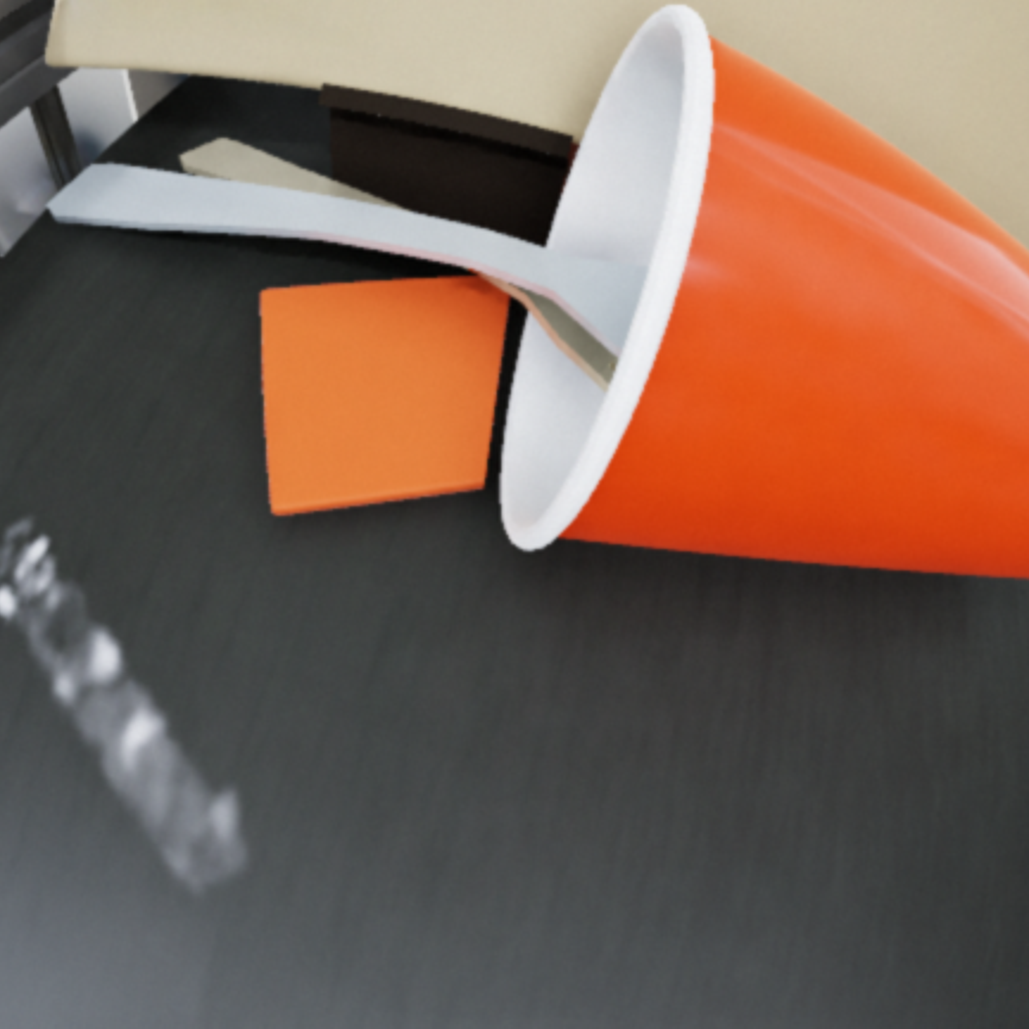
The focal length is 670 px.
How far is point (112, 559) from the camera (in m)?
0.095
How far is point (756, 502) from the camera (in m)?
0.070
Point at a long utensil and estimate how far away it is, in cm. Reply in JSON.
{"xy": [611, 286], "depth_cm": 10.9}
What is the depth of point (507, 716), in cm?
9.4
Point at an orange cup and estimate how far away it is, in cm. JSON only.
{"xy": [1018, 424], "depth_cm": 6.8}
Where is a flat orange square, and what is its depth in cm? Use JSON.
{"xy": [424, 364], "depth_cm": 12.0}
